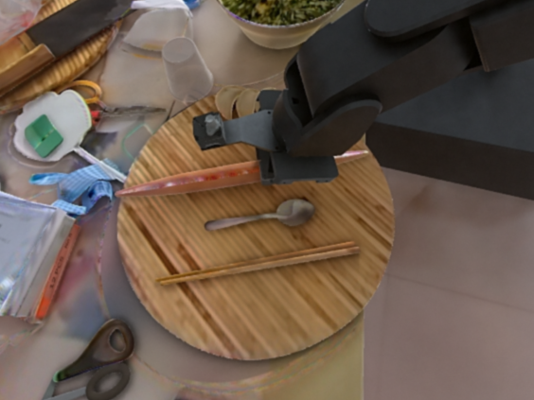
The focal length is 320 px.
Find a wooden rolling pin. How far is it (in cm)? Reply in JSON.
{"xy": [197, 179], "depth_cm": 39.2}
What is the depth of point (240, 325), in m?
0.353
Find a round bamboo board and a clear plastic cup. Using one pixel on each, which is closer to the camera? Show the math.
Round bamboo board: pixel (297, 307), depth ≈ 35.7 cm
Clear plastic cup: pixel (182, 79), depth ≈ 46.5 cm
Compare the depths: 35.7 < 46.5
Closer to the camera: round bamboo board
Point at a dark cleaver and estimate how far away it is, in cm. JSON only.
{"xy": [49, 36], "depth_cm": 56.0}
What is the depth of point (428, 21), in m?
0.177
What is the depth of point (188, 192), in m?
0.403
